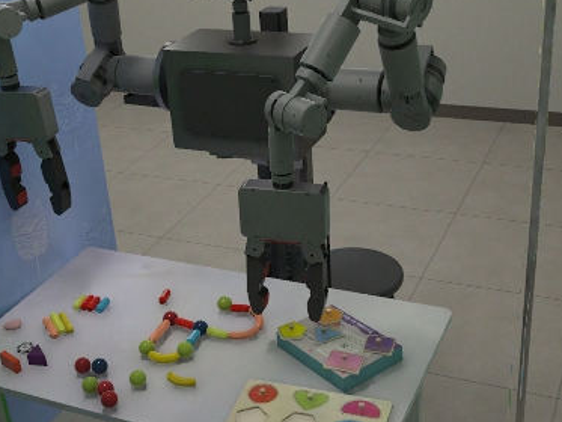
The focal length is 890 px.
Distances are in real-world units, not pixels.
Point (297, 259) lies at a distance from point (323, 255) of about 0.7m.
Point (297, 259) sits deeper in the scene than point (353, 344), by 0.6m.
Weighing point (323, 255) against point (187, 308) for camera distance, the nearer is point (323, 255).
